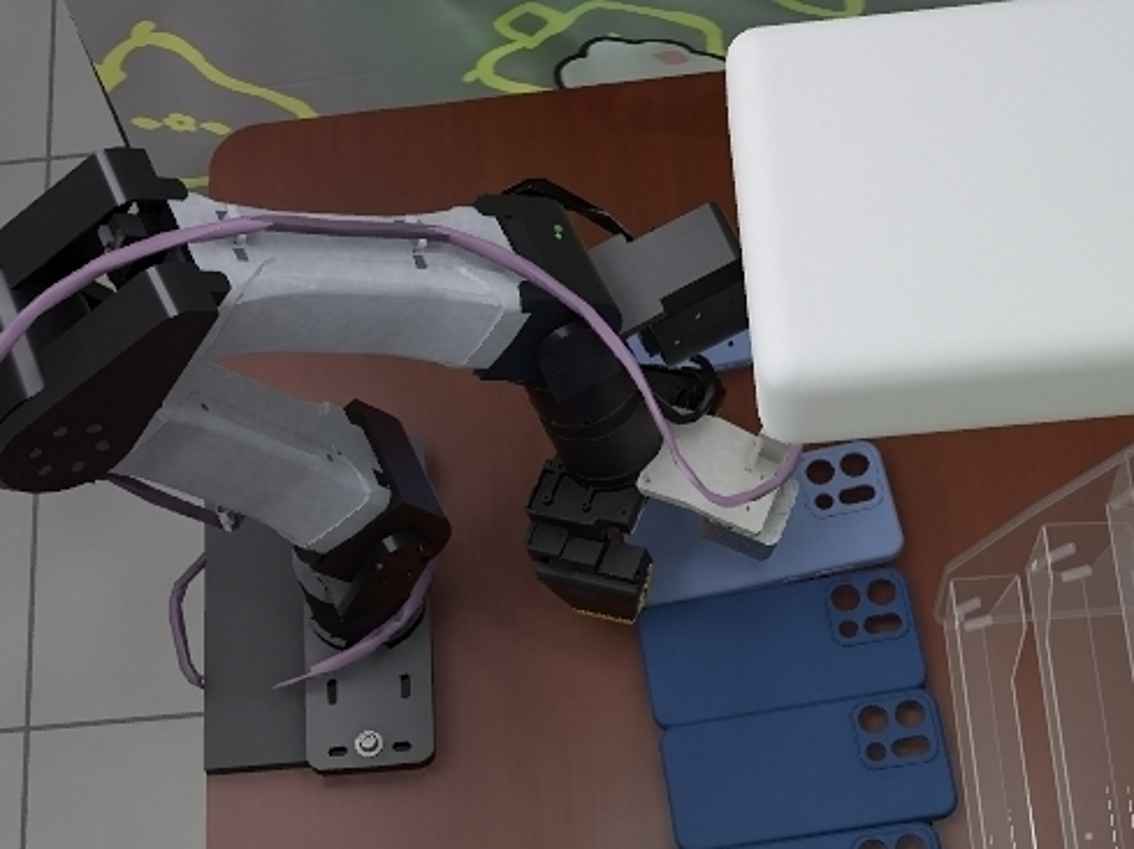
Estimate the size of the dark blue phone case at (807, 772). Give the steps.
True size ≈ 14.9 cm
Endpoints: (668, 794), (948, 751)
Size in the image = √((948 − 668)² + (794 − 751)²) = 283 px
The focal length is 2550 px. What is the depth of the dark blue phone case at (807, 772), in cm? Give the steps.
Distance from the camera = focal length × true size ÷ size in the image = 2550 × 14.9 ÷ 283 = 134.3 cm
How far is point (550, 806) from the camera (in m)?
1.37
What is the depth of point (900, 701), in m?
1.36
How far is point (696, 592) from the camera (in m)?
1.40
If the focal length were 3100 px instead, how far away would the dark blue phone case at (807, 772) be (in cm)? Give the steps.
Distance from the camera = focal length × true size ÷ size in the image = 3100 × 14.9 ÷ 283 = 163.2 cm
